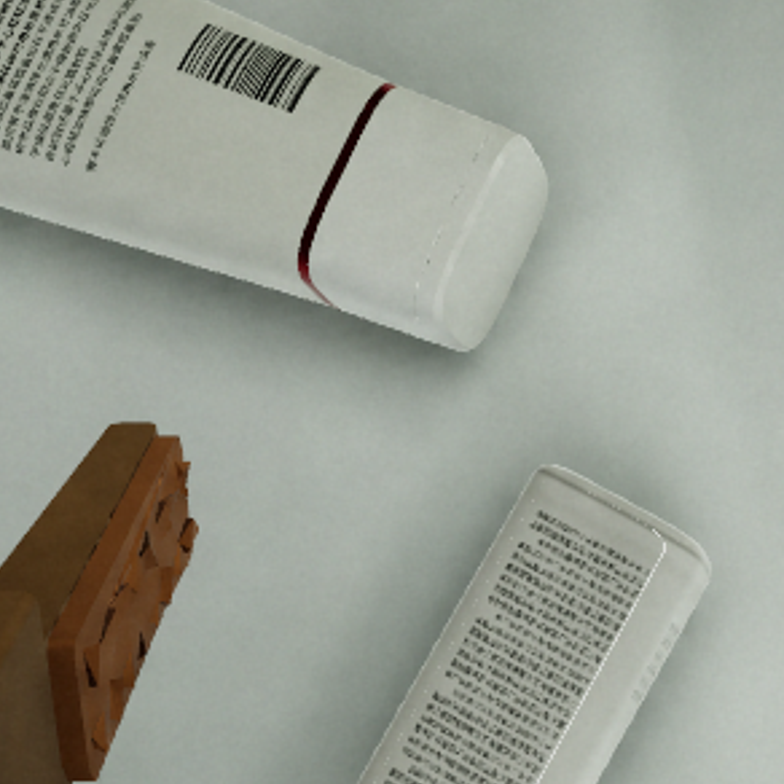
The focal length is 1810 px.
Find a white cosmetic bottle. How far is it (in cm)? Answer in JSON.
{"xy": [610, 578], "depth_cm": 26.4}
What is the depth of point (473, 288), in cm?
29.1
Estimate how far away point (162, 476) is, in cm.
15.3
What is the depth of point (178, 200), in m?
0.29
